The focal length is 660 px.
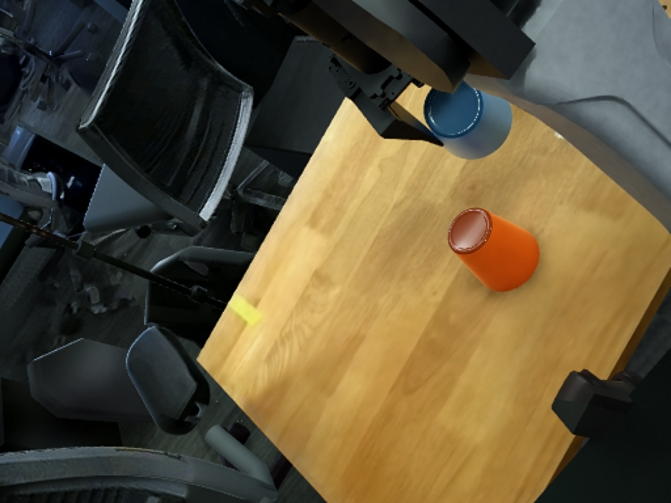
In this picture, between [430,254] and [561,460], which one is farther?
[430,254]

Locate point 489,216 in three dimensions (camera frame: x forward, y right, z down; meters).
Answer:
(0.682, 0.158, -0.036)

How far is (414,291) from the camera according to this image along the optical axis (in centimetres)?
82.1

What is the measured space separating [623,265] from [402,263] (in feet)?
0.914

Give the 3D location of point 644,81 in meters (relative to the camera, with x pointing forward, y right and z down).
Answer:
(0.245, 0.114, -0.063)

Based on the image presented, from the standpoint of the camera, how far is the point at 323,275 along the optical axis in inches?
37.22

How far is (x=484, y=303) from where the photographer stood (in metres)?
0.746

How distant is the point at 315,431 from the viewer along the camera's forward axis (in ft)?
2.763

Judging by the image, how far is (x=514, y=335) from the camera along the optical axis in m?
0.705

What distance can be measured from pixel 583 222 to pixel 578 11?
0.507 metres

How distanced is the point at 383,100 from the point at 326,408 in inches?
17.28

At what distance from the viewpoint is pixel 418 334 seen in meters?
0.791

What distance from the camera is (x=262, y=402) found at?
92.8 centimetres

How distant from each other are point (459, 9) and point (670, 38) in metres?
0.087

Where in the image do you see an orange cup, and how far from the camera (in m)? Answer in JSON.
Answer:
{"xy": [490, 244], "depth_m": 0.676}

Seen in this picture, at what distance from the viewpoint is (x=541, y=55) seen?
0.233 m

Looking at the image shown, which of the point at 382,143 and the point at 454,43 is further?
the point at 382,143

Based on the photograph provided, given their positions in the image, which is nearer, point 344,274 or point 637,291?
point 637,291
